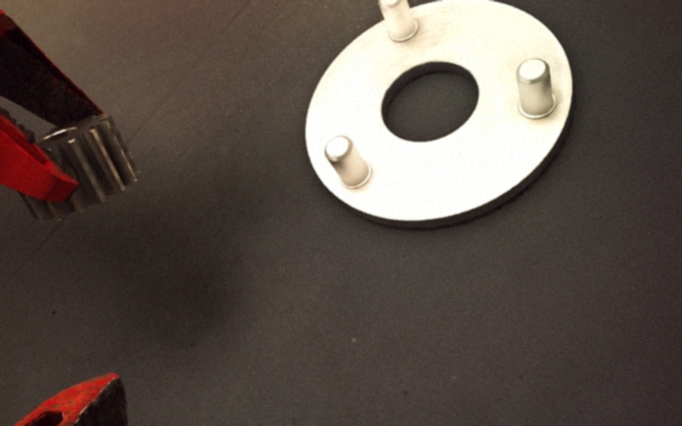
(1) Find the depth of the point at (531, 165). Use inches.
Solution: about 10.5 in
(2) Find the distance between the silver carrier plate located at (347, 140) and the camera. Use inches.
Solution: about 11.0 in
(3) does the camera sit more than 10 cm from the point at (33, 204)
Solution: yes
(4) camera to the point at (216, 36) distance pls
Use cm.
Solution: about 40.5 cm
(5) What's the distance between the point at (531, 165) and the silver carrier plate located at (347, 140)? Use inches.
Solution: about 3.3 in
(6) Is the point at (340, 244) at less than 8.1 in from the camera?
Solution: no
